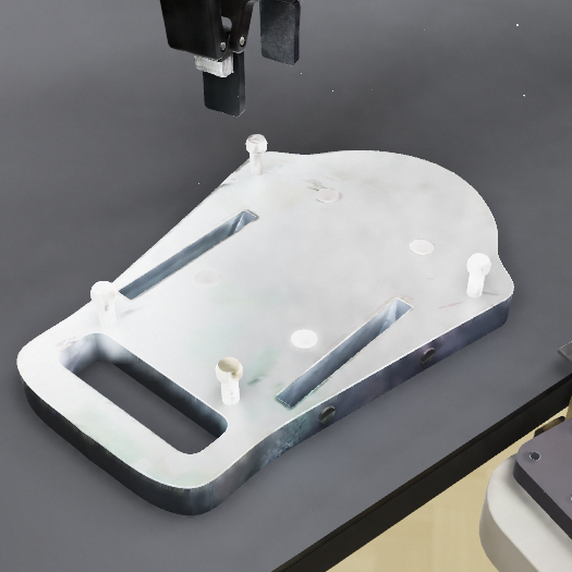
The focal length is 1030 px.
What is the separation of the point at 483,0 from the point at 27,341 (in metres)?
0.494

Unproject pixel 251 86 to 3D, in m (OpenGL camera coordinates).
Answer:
(-0.024, 0.140, -0.739)

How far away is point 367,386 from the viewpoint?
504 millimetres

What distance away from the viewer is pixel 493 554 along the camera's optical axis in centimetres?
48.5

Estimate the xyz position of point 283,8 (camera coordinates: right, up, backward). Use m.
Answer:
(-0.001, 0.153, -0.579)

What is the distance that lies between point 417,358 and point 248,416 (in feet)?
0.316

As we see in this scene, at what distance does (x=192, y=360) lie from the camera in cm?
50.8

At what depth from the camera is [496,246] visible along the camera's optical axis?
57.4 cm

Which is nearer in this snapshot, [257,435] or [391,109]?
[257,435]

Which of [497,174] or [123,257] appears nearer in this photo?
[123,257]

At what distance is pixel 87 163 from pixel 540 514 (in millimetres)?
363

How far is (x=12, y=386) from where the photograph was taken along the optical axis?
0.525 m

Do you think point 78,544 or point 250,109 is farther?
point 250,109

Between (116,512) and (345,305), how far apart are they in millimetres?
158

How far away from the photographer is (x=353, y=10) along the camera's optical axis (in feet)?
2.712

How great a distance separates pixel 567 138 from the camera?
2.276 ft

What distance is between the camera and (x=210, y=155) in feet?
2.216

